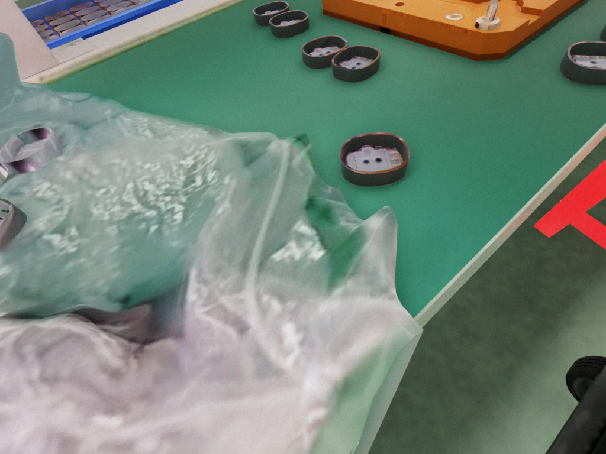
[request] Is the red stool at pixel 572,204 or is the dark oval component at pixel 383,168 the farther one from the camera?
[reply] The red stool, by depth.
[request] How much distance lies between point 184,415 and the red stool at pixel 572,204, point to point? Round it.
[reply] 104 cm or so.
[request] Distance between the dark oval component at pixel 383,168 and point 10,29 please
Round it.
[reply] Somewhere around 26 cm.
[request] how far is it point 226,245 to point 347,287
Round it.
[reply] I'd say 5 cm.
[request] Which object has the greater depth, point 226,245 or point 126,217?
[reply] It would be point 126,217.
